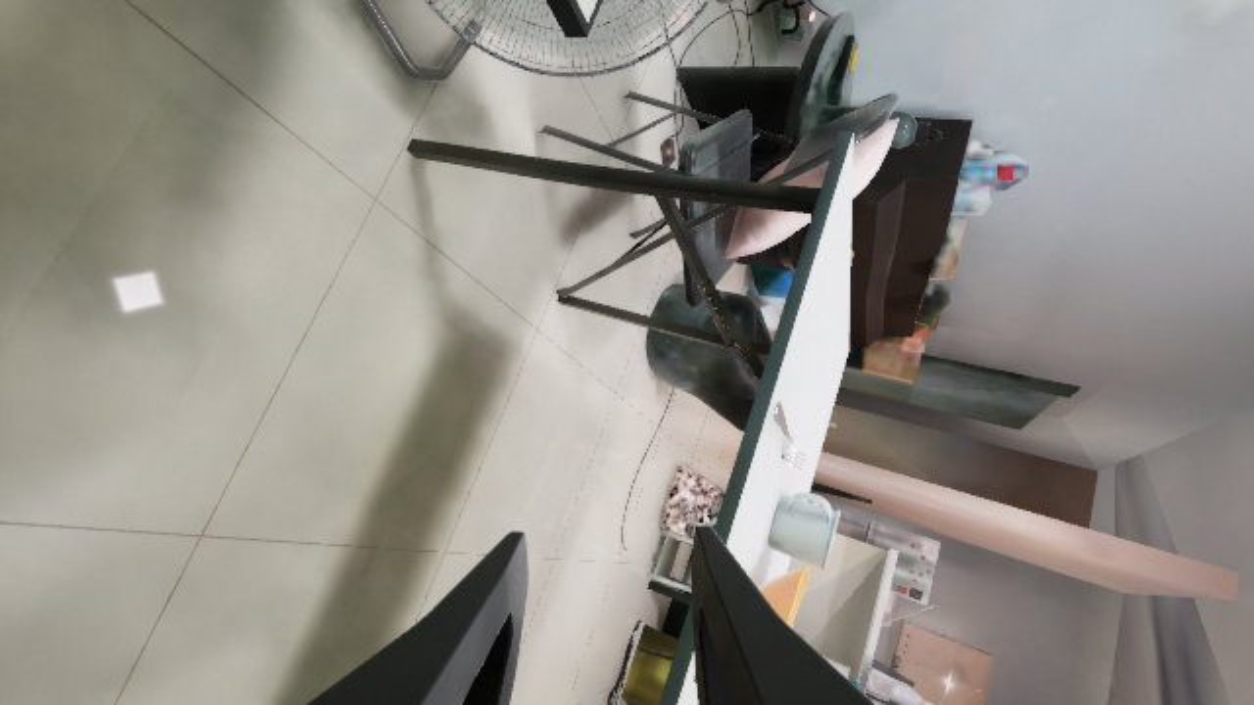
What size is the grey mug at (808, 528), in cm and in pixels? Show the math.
True size ≈ 8.5 cm
Endpoints: (772, 517), (834, 537)
Apparent size = √((834 - 772)² + (537 - 517)²) = 65 px
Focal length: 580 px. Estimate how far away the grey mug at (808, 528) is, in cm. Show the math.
Distance from the camera = focal length · true size / apparent size = 580 · 8.5 / 65 = 75.8 cm
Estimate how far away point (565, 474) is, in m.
1.85
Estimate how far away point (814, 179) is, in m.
1.18
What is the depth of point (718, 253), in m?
1.46
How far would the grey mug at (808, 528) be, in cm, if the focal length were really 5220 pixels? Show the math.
Distance from the camera = focal length · true size / apparent size = 5220 · 8.5 / 65 = 682.6 cm
